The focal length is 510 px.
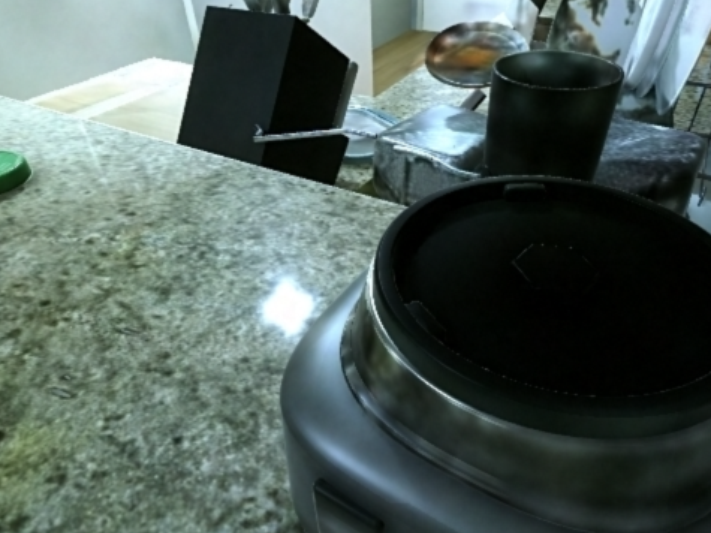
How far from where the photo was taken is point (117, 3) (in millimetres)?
2261

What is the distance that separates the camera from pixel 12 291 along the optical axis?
35.6 cm

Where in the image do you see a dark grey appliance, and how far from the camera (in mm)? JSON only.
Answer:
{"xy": [463, 404], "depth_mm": 131}

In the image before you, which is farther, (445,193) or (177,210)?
(177,210)

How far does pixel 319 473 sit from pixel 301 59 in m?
0.477

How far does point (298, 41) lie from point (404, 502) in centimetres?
49.4

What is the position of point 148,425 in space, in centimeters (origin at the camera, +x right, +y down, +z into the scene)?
(-10.5, 8.2, 26.3)

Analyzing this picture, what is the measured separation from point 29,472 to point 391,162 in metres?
0.435

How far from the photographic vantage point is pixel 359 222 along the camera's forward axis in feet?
1.317

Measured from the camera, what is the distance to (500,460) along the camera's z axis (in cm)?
13.2

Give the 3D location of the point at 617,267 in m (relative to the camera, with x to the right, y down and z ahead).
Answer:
(0.090, 0.000, 0.170)

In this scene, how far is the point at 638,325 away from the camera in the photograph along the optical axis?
5.85 inches

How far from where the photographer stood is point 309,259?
1.203 feet

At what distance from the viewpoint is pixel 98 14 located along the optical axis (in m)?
2.205

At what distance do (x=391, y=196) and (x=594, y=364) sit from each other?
471 millimetres

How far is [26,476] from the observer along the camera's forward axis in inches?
9.65

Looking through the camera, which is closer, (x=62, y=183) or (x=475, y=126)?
(x=62, y=183)

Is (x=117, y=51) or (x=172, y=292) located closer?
(x=172, y=292)
